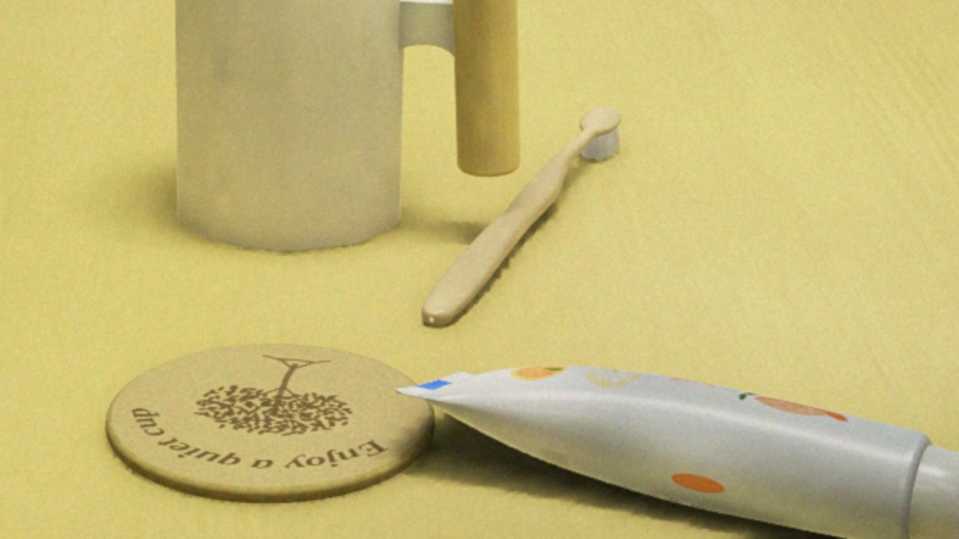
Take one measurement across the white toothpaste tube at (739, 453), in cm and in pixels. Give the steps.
Actual size ≈ 14.9 cm
Edges: (425, 383), (912, 492)
Apparent size = √((912 - 425)² + (492 - 383)²) = 499 px
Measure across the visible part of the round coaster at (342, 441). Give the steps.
Actual size ≈ 9.9 cm
Edges: (105, 423), (435, 423)
Apparent size = 435 - 105 = 330 px
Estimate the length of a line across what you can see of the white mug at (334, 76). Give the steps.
Actual size ≈ 12.2 cm
Edges: (175, 79), (518, 74)
Apparent size = √((518 - 175)² + (79 - 74)²) = 343 px
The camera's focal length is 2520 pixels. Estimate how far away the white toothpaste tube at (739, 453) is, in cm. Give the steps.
Depth = focal length · actual size / apparent size = 2520 · 14.9 / 499 = 75.2 cm
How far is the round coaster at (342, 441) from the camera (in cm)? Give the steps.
Depth = focal length · actual size / apparent size = 2520 · 9.9 / 330 = 75.6 cm
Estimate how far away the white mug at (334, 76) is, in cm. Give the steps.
Depth = focal length · actual size / apparent size = 2520 · 12.2 / 343 = 89.6 cm
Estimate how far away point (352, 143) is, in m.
0.888
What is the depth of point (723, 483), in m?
0.715
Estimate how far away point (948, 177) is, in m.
0.993
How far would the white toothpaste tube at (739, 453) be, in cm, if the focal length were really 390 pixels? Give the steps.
Depth = focal length · actual size / apparent size = 390 · 14.9 / 499 = 11.6 cm
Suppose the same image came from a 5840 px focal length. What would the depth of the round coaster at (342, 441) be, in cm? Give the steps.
Depth = focal length · actual size / apparent size = 5840 · 9.9 / 330 = 175.2 cm
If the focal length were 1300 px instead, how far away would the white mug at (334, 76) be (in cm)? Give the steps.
Depth = focal length · actual size / apparent size = 1300 · 12.2 / 343 = 46.2 cm
